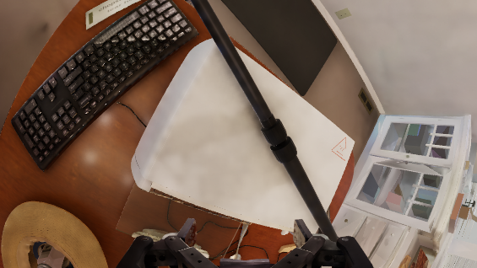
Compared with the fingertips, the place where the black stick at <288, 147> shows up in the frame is higher.
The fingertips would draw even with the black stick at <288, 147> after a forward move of 0.108 m.
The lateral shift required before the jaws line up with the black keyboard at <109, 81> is 0.264 m left.
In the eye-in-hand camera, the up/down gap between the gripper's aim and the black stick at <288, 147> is 0.059 m up.
